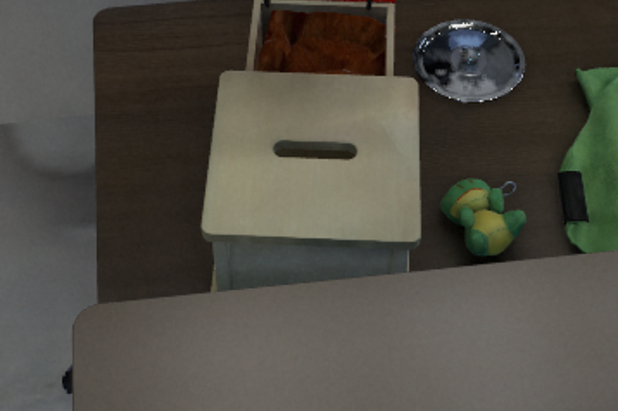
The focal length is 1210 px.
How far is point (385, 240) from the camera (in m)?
0.805
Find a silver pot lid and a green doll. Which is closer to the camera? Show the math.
Silver pot lid: at (468, 69), depth ≈ 104.9 cm
Green doll: at (491, 239), depth ≈ 91.3 cm
Depths: 91.3 < 104.9
Closer: green doll
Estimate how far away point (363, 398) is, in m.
0.714
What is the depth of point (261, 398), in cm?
71.4
